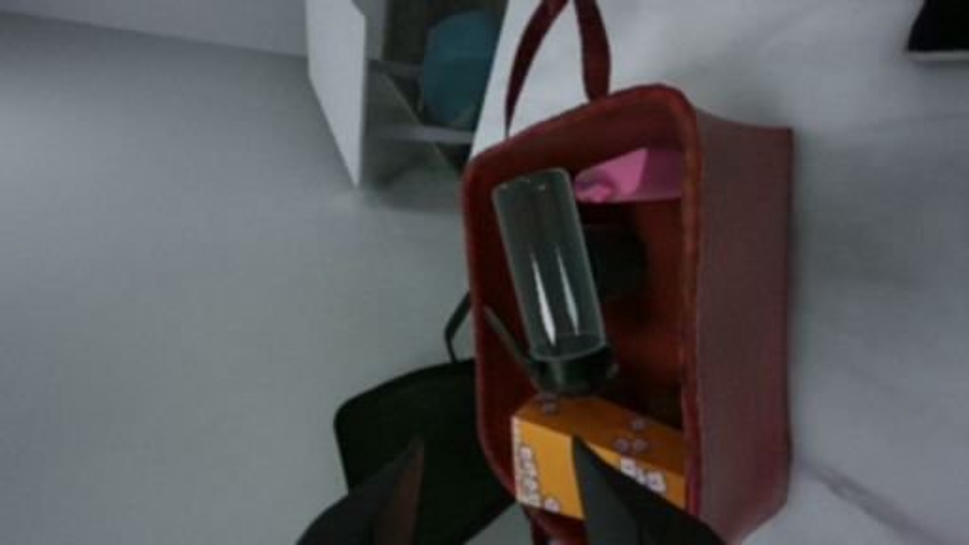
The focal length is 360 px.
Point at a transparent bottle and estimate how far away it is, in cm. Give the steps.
Pixel: (542, 235)
Edge pixels: (527, 174), (572, 357)
Apparent size = sqrt((572 - 527)^2 + (357 - 174)^2) = 188 px
True size ≈ 16.7 cm
Depth = focal length * true size / apparent size = 360 * 16.7 / 188 = 32.0 cm
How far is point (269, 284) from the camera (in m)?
1.303
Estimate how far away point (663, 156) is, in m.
0.279
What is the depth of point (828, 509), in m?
0.290
